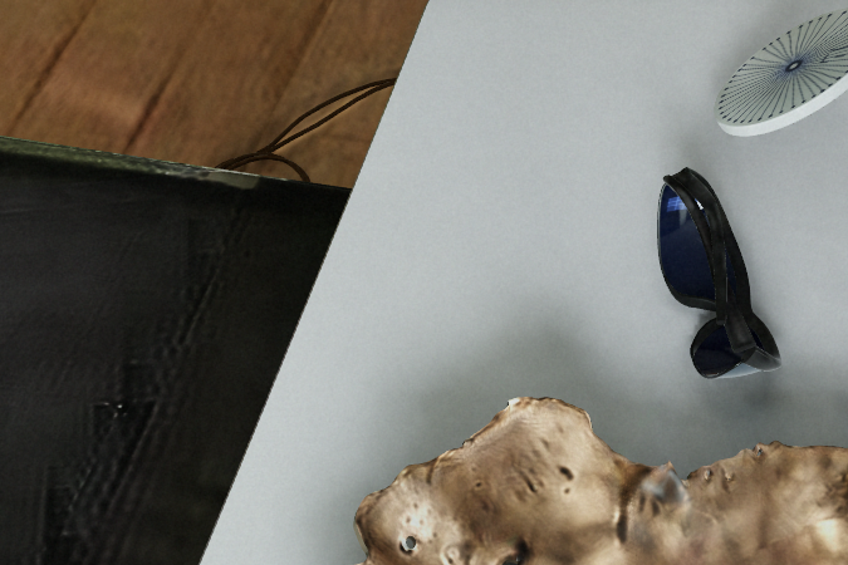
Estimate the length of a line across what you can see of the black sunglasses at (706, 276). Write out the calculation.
Actual span: about 4.2 cm
Edges: (669, 291), (744, 262)
Span in pixels = sqrt((744 - 669)^2 + (291 - 262)^2) = 80 px
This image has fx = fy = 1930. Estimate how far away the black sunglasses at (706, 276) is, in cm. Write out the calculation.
Depth = focal length * actual span / span in pixels = 1930 * 4.2 / 80 = 101.3 cm
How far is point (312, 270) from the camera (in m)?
1.314
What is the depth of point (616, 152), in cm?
107.6
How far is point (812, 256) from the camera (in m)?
1.019
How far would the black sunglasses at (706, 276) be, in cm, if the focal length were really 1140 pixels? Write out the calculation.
Depth = focal length * actual span / span in pixels = 1140 * 4.2 / 80 = 59.9 cm
